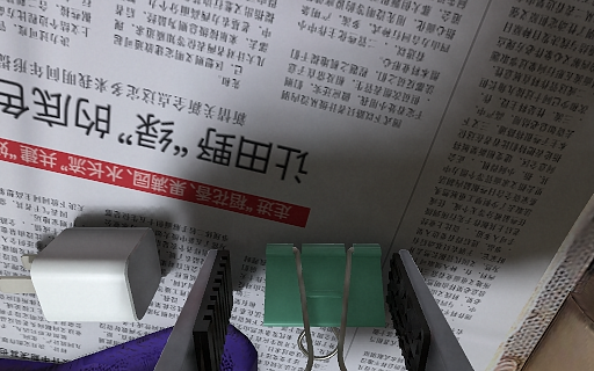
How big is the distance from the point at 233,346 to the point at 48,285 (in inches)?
2.86

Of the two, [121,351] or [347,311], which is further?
[121,351]

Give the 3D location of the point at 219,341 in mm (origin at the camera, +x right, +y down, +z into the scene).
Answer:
(-24, 48, 124)

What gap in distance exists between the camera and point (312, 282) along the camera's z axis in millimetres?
139

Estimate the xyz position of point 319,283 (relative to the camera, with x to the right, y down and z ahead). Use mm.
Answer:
(8, 34, 139)

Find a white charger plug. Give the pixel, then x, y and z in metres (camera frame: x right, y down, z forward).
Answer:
[67, 288], at (-0.071, 0.032, 0.123)

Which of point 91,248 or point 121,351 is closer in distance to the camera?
point 91,248

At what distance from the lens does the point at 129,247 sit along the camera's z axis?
12.8 centimetres

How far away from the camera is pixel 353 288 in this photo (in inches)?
5.43

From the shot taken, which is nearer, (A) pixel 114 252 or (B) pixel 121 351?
(A) pixel 114 252

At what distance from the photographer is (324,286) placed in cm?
13.8

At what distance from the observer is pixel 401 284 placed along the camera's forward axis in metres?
0.13

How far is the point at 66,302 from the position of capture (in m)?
0.13

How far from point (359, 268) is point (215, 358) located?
0.06 metres

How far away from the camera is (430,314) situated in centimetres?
11.2

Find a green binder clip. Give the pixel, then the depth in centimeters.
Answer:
(345,300), 13.3 centimeters

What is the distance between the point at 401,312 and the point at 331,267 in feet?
0.09

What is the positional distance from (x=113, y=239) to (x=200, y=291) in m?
0.04

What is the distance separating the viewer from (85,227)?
5.56 inches
